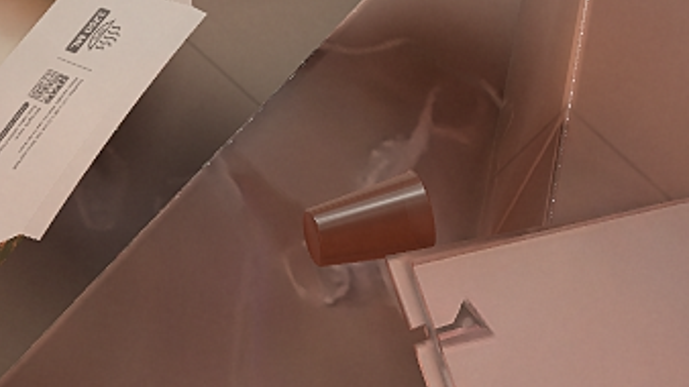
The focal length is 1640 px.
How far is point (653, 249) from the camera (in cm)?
111.1
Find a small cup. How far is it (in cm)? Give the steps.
Pixel: (382, 210)
Edge pixels: (303, 237), (430, 205)
Apparent size = √((430 - 303)² + (237 - 205)²) = 131 px
True size ≈ 9.8 cm
Distance from the camera = focal length · true size / apparent size = 1640 · 9.8 / 131 = 122.7 cm
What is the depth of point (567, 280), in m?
1.090
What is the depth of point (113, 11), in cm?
103.0
